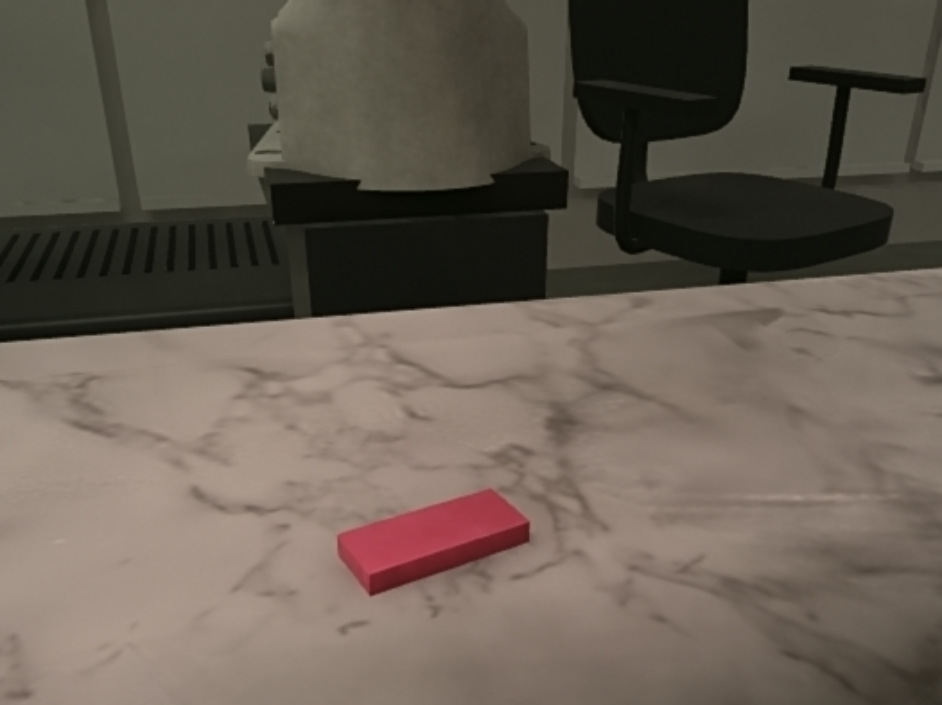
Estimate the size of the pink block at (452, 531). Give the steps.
Actual size: about 4.4 cm
Edge pixels: (348, 567), (518, 510)
Apparent size = sqrt((518 - 348)^2 + (567 - 510)^2) = 179 px
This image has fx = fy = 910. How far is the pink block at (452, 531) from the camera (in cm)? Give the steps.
Distance from the camera = focal length * actual size / apparent size = 910 * 4.4 / 179 = 22.4 cm
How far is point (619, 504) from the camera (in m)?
0.243
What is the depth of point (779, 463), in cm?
26.5
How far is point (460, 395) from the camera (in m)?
0.302
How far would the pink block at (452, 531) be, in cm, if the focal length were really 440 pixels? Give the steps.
Distance from the camera = focal length * actual size / apparent size = 440 * 4.4 / 179 = 10.8 cm
